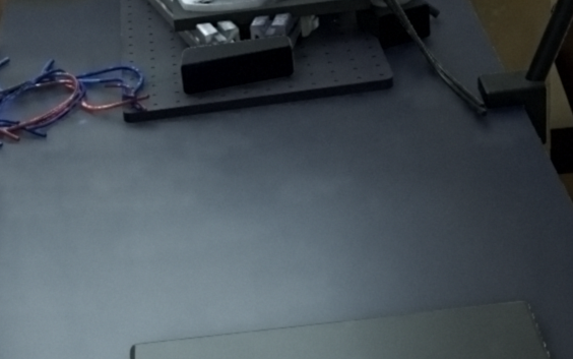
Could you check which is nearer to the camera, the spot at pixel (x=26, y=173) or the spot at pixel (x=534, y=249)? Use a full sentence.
Comparing the spot at pixel (x=26, y=173) and the spot at pixel (x=534, y=249), the smaller distance from the camera belongs to the spot at pixel (x=534, y=249).

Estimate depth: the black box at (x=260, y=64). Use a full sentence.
The black box at (x=260, y=64) lies at roughly 1.56 metres from the camera.

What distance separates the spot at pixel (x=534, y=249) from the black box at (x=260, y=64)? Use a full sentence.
Measured in 3D, the distance from the spot at pixel (x=534, y=249) to the black box at (x=260, y=64) is 0.44 metres.

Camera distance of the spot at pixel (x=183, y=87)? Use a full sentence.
The distance from the camera to the spot at pixel (x=183, y=87) is 1.55 metres.

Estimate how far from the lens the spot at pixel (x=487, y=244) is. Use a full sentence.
Seen from the camera, the spot at pixel (x=487, y=244) lies at a depth of 1.26 metres.

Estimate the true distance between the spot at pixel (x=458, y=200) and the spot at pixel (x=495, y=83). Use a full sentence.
The direct distance between the spot at pixel (x=458, y=200) and the spot at pixel (x=495, y=83) works out to 0.21 metres.

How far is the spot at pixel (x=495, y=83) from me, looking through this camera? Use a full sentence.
The distance between the lens and the spot at pixel (x=495, y=83) is 1.50 metres.

